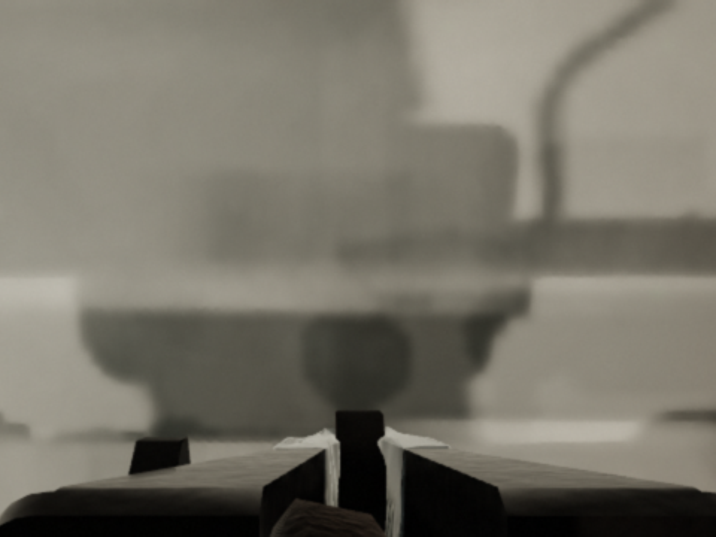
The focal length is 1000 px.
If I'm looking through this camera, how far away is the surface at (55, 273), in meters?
0.20 m or so.
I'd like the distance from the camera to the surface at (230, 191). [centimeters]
19 cm.
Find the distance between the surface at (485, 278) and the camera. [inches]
8 in from the camera.
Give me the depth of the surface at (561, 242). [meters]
0.20 m.
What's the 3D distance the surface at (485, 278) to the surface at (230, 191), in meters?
It comes to 0.06 m.
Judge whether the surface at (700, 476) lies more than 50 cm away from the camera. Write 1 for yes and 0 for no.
0
